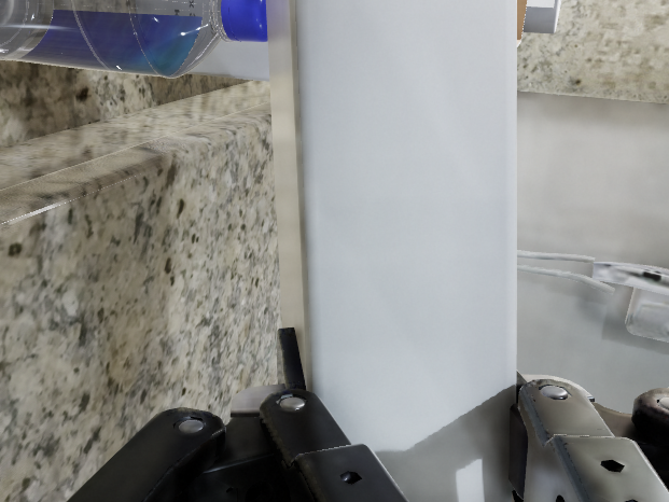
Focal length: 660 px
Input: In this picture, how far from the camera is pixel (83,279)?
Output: Roughly 0.305m.
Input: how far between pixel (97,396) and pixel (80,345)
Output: Roughly 0.038m.
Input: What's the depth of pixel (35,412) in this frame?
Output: Roughly 0.289m.
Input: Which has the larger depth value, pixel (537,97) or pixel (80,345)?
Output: Pixel (537,97).
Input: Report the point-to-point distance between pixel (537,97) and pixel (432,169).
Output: Roughly 1.025m.
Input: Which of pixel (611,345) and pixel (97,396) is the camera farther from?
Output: Pixel (611,345).
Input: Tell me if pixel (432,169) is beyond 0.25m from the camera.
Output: Nope.
